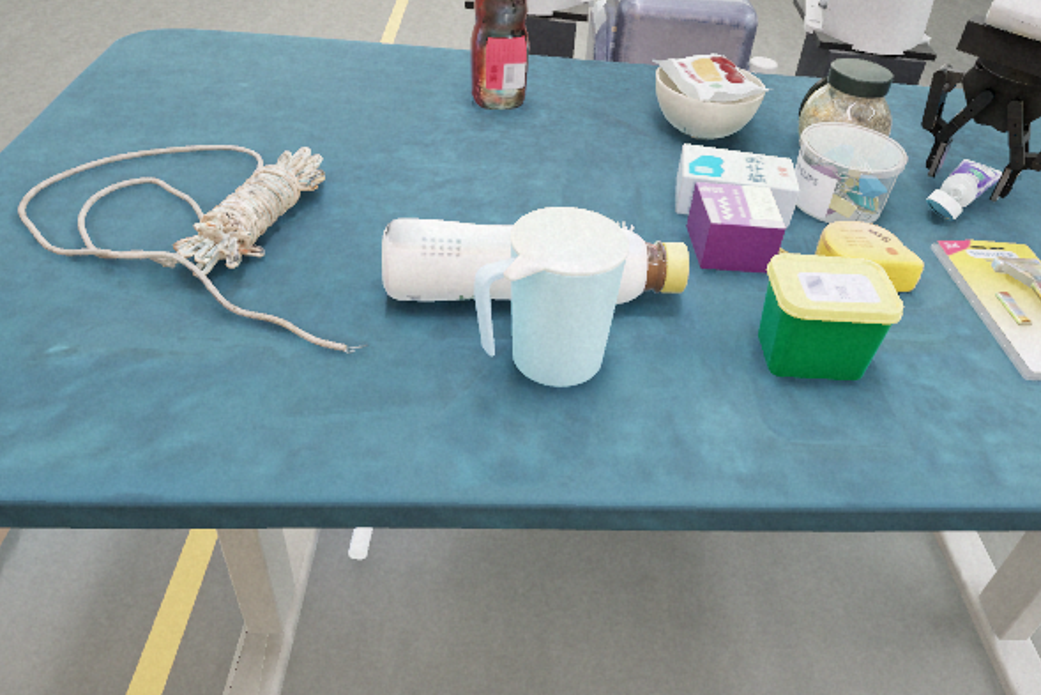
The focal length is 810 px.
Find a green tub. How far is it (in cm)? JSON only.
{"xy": [808, 349], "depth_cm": 57.5}
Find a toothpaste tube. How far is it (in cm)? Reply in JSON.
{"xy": [972, 175], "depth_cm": 80.5}
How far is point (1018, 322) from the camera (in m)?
0.665
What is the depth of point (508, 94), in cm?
87.7
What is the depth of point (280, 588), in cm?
111.3
